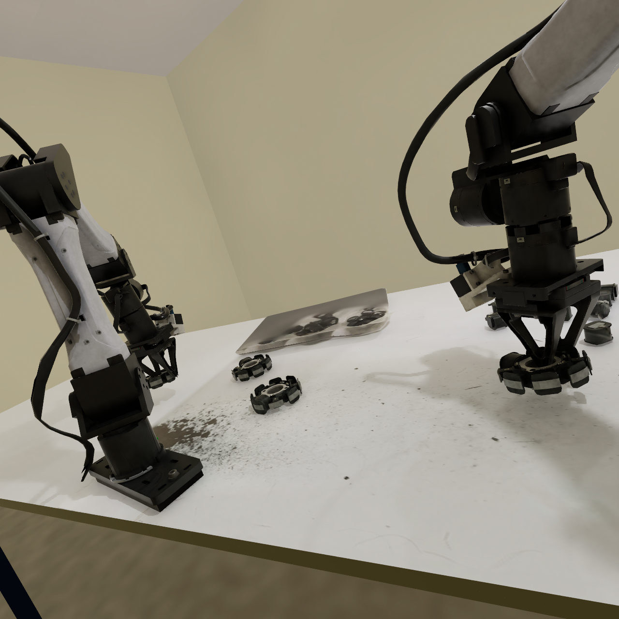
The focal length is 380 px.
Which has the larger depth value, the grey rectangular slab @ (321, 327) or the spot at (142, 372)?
The grey rectangular slab @ (321, 327)

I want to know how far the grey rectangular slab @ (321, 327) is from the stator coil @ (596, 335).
0.530 meters

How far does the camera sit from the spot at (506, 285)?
0.380 meters

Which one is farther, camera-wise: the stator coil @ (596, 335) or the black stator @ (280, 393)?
The black stator

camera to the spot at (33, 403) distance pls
0.433 meters

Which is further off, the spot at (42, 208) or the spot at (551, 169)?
The spot at (42, 208)

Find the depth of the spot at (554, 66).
0.286 meters

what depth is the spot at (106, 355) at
0.474 meters

